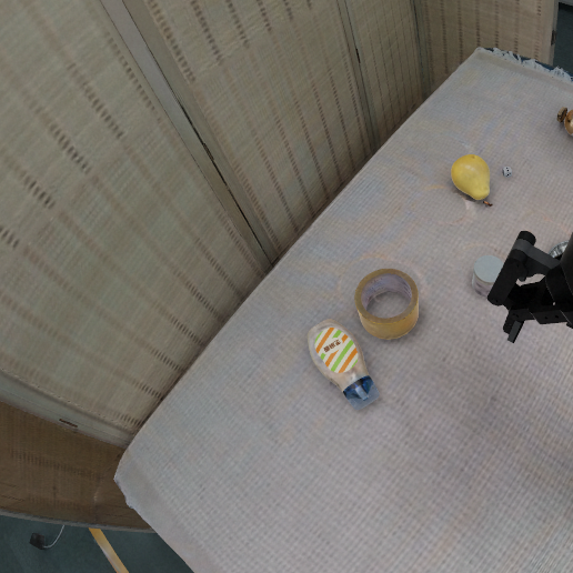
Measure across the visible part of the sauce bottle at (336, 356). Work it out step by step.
Actual size ≈ 6.9 cm
Endpoints: (318, 368), (358, 343)
Size in the image = sqrt((358 - 318)^2 + (368 - 343)^2) = 47 px
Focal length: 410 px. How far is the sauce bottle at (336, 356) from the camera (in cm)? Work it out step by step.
Depth = focal length * actual size / size in the image = 410 * 6.9 / 47 = 60.2 cm
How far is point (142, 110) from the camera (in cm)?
48.6
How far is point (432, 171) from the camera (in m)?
0.76
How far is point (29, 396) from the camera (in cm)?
49.0
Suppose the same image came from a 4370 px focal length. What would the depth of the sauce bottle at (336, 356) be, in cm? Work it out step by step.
Depth = focal length * actual size / size in the image = 4370 * 6.9 / 47 = 641.6 cm
